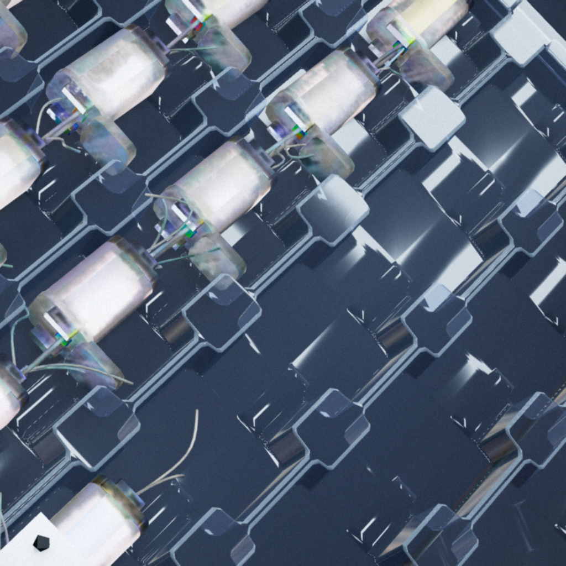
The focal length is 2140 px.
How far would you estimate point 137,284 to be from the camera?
0.75 m

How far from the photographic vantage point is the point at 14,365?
0.71m

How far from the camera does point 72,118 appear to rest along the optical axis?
0.77 m

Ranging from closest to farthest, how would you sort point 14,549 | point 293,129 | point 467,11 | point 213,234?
point 14,549
point 213,234
point 293,129
point 467,11

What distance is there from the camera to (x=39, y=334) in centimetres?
73.9

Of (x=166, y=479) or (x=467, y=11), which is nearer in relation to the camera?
(x=166, y=479)

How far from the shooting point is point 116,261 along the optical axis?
2.455 feet

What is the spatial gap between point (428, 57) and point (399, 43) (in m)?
0.01

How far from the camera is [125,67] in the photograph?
0.79m

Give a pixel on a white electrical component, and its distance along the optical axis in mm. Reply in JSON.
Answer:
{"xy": [115, 84], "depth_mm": 782}

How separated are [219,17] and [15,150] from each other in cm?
11.3

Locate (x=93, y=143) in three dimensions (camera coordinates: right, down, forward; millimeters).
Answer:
(-69, -51, 782)

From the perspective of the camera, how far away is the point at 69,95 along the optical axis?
2.534 feet

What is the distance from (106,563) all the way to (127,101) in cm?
18.1

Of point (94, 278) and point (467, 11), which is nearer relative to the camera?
point (94, 278)

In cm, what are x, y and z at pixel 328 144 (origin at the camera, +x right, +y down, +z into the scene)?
(1.7, -5.3, 81.7)

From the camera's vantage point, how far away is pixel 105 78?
2.564ft
